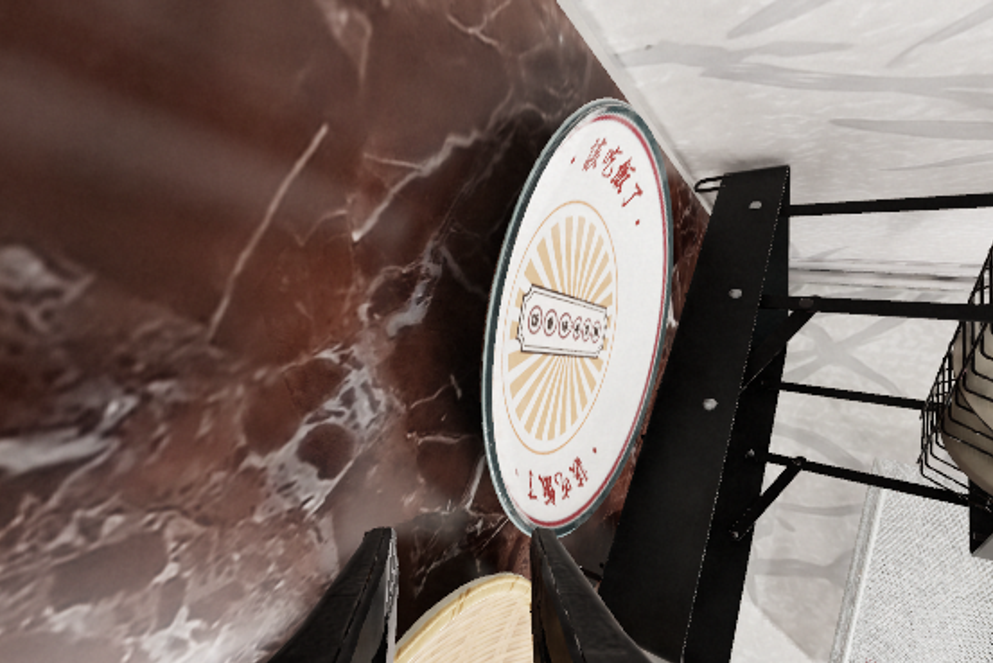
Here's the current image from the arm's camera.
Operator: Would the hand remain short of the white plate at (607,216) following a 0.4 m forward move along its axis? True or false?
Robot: false
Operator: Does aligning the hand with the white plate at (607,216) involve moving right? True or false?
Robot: true
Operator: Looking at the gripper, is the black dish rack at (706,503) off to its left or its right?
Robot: Relative to my fingers, the black dish rack at (706,503) is on my right.
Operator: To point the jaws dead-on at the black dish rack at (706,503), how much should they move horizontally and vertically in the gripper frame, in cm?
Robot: The sideways and vertical offset from the gripper's axis to the black dish rack at (706,503) is 14.0 cm to the right and 12.3 cm down.
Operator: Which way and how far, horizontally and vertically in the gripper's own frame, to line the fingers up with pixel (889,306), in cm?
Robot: To center pixel (889,306) on the tool axis, the gripper moves 26.9 cm to the right and 2.7 cm down.
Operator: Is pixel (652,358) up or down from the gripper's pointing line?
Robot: To aim directly at pixel (652,358), the end effector must shift, in its own frame, down.
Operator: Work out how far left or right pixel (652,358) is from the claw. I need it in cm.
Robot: Centering the tool tip on pixel (652,358) calls for a sideways translation of 11.8 cm to the right.
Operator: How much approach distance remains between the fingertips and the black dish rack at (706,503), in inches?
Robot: Projected onto the approach axis, the distance from the fingertips to the black dish rack at (706,503) comes to 5.7 in.
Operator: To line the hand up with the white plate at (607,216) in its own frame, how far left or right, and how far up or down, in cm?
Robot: The sideways and vertical offset from the gripper's axis to the white plate at (607,216) is 7.3 cm to the right and 3.4 cm up.
